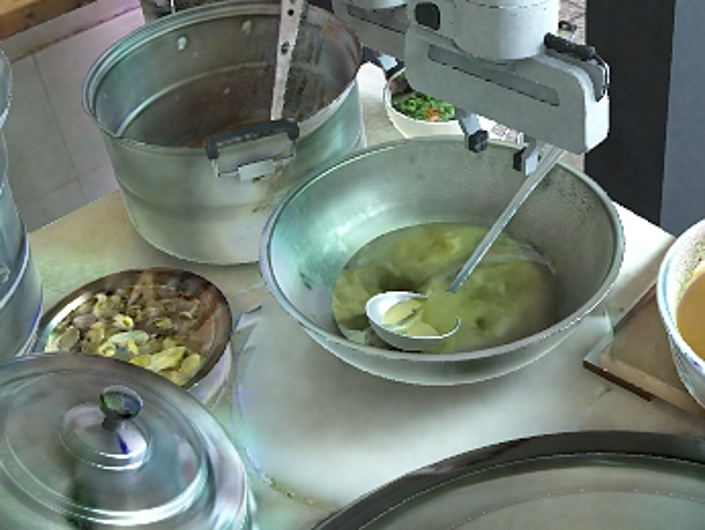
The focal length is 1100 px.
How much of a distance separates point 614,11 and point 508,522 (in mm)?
878

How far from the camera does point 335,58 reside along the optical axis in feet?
4.045

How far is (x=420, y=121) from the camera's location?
3.970 feet

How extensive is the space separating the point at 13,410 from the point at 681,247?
0.563 meters

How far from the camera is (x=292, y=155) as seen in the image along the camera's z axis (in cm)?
106.5

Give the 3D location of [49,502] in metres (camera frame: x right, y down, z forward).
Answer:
(-0.213, 0.167, 0.799)

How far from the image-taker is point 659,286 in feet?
2.980

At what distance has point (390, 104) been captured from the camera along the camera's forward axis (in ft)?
4.197

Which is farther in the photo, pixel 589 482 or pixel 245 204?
pixel 245 204

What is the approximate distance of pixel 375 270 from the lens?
1.095 meters

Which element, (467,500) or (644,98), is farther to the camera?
(644,98)

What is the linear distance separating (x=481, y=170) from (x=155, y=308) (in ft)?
1.170

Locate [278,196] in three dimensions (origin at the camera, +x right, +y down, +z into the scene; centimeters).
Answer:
(-7.4, -6.8, 110.2)

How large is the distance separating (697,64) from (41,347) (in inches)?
36.64

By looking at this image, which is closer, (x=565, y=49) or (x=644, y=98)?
(x=565, y=49)

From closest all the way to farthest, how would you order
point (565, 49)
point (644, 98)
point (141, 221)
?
point (565, 49) → point (141, 221) → point (644, 98)

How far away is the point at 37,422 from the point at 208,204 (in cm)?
31.8

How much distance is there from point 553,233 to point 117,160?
44.4cm

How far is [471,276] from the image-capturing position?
106.4 cm

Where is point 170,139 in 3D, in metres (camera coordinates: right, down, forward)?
(-0.217, -0.149, 1.320)

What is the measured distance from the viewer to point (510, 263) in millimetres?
1068

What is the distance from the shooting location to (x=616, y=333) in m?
1.013

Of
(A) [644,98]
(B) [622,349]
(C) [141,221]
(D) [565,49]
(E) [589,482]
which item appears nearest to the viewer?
(E) [589,482]
